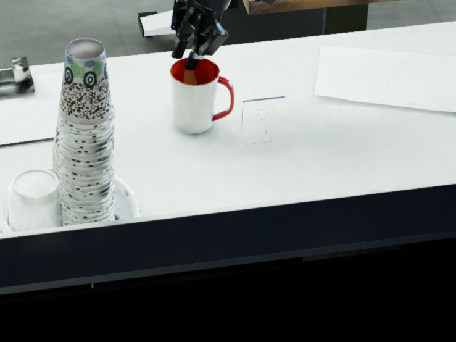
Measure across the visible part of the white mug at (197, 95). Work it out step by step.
Actual span ~ 11.4 cm
Edges: (170, 95), (234, 95)
Span in the image = 234 - 170 = 64 px
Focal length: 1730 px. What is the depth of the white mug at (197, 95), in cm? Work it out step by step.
Distance from the camera = focal length * actual span / span in the image = 1730 * 11.4 / 64 = 308.2 cm
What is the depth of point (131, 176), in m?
3.019
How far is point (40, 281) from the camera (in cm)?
280.3
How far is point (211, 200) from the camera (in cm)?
296.9
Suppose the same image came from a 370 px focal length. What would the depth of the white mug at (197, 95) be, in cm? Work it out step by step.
Distance from the camera = focal length * actual span / span in the image = 370 * 11.4 / 64 = 65.9 cm
